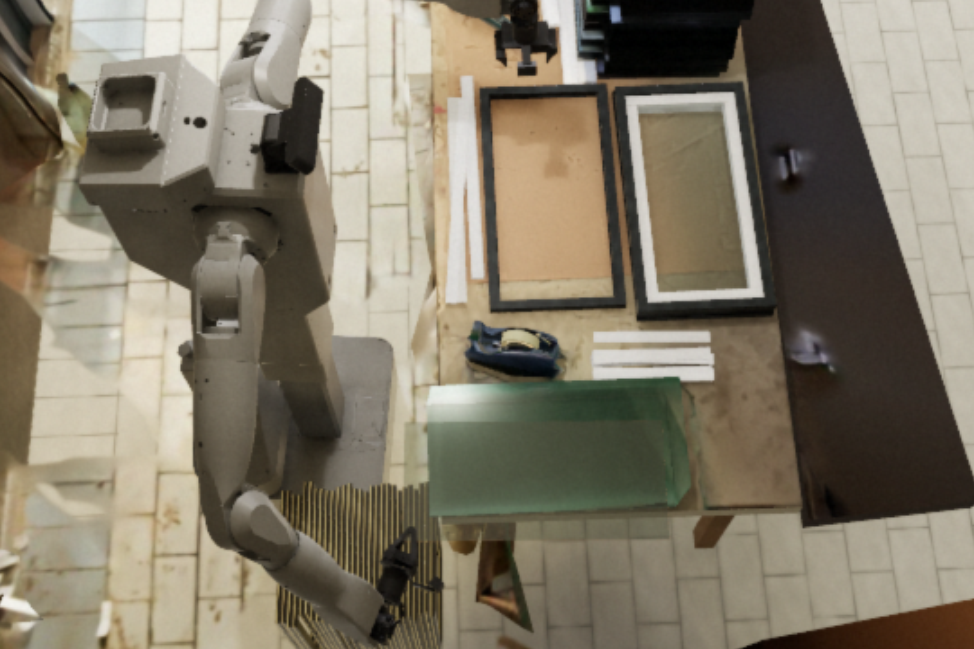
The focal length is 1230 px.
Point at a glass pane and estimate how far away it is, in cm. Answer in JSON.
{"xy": [543, 462], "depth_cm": 266.9}
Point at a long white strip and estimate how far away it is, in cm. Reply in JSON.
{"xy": [460, 136], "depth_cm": 301.8}
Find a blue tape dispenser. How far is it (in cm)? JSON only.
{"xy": [509, 357], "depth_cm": 277.0}
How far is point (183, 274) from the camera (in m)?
2.482
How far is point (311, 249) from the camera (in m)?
2.357
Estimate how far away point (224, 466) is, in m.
2.192
